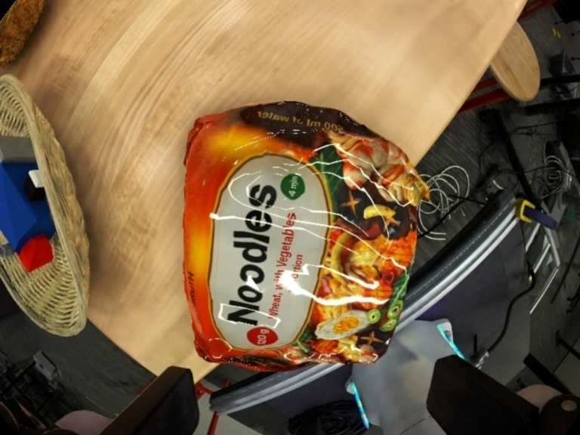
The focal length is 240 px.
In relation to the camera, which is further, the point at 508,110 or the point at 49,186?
the point at 508,110

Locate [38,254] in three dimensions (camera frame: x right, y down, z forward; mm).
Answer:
(-201, 29, 116)

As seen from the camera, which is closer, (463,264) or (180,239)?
(180,239)

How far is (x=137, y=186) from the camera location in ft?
0.48

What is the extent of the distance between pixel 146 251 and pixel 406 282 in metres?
0.17

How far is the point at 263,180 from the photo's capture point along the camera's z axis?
108 millimetres

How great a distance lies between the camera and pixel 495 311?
0.29m

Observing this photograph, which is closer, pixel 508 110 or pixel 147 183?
pixel 147 183

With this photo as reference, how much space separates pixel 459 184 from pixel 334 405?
4.398ft

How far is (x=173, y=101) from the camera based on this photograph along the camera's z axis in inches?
5.24

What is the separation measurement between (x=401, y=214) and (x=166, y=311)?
0.18 m

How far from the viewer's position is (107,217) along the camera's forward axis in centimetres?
15.0

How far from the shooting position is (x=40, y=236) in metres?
0.12

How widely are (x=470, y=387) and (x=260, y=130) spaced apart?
11.4cm

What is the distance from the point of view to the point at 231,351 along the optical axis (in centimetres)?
13.0

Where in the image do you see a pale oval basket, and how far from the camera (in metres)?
[68,233], 0.099 metres

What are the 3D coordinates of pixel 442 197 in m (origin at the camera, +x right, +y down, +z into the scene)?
(0.856, -0.113, 1.169)

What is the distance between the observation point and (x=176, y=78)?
0.425 ft
